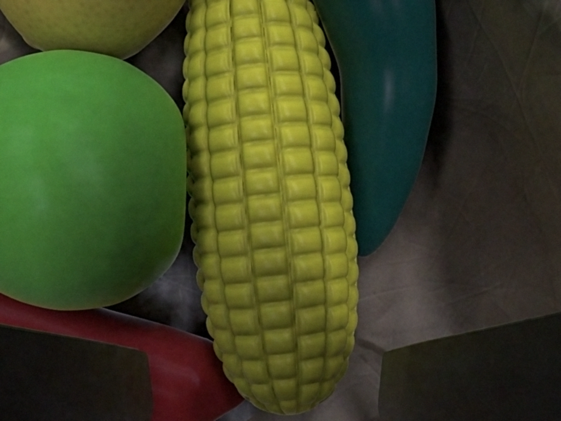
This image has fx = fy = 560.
Question: How far is it, along the gripper's heading, from the fingertips to the surface at (245, 5)?
Answer: Measured along the approach axis, the fingertips are short of the surface at (245, 5) by 3.0 centimetres.

Question: In the left-right direction, how far is the yellow toy corn from the fingers?
Answer: The TCP must translate sideways to align with the yellow toy corn, by 0.2 centimetres left.

Question: How far forward until the jaws are level with the yellow toy corn?
Answer: In the pointing direction, the distance still to close between the jaws and the yellow toy corn is 0.8 centimetres.

Question: Gripper needs to go left or right to reach the surface at (557, 181)?
Answer: The surface at (557, 181) is positioned to the gripper's right.

Question: If the end effector should aim straight at the surface at (245, 5), what in-plane move is needed?
Answer: For a straight-on approach to the surface at (245, 5), shift the end effector 0.4 centimetres left and 5.3 centimetres up.

Question: Tell me the sideways distance I'd have to cover to line up with the surface at (290, 93).
Answer: The left-right offset of the surface at (290, 93) with respect to the end effector is 0.4 centimetres right.

Question: How far forward until the jaws are level with the surface at (557, 181)?
Answer: The axial distance from the jaws to the surface at (557, 181) is 2.1 centimetres.

Question: Estimate how far from the lens the surface at (290, 93) is.
Answer: The surface at (290, 93) is at a depth of 9.3 centimetres.

